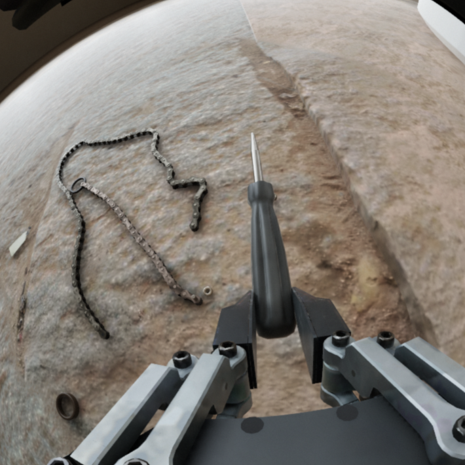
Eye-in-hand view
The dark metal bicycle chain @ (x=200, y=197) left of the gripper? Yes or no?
yes
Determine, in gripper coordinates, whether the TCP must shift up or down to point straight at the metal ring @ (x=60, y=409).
down
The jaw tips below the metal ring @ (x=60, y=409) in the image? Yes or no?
no
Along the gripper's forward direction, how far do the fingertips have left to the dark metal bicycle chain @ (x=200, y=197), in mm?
156 mm
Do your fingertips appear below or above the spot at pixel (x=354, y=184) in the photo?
below
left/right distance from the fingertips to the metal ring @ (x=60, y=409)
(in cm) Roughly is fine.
left by 22 cm
